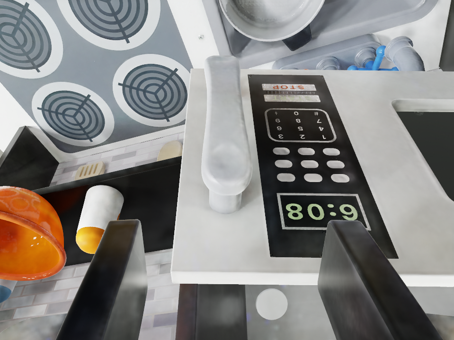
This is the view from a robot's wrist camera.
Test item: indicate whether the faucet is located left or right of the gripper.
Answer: right
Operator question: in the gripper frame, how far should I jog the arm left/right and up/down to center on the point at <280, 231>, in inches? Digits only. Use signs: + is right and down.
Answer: (0.9, 1.0)
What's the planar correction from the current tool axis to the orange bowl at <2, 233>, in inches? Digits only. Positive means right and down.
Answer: (-8.5, 5.7)
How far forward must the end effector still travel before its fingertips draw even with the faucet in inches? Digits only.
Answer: 10.6
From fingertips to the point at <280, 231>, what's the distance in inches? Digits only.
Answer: 2.2
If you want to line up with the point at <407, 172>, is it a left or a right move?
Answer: right
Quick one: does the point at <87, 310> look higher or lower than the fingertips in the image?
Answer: lower
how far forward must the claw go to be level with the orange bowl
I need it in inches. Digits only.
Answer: 8.4
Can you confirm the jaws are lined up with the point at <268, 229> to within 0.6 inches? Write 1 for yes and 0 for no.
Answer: 0
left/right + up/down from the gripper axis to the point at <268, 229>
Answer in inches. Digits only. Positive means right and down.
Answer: (0.7, 1.0)
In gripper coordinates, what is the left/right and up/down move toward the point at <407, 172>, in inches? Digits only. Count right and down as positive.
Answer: (3.4, 0.6)
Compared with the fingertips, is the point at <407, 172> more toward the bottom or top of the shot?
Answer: top
